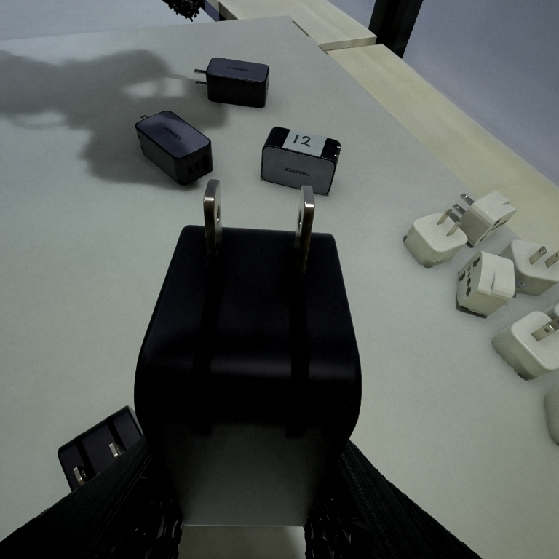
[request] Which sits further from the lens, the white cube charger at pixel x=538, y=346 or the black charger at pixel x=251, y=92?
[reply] the black charger
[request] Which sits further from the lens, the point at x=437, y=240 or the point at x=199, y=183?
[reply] the point at x=199, y=183
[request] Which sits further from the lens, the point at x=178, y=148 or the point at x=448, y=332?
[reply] the point at x=178, y=148
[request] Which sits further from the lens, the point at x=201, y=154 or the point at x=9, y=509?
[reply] the point at x=201, y=154
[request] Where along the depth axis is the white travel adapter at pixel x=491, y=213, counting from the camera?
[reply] 0.281 m
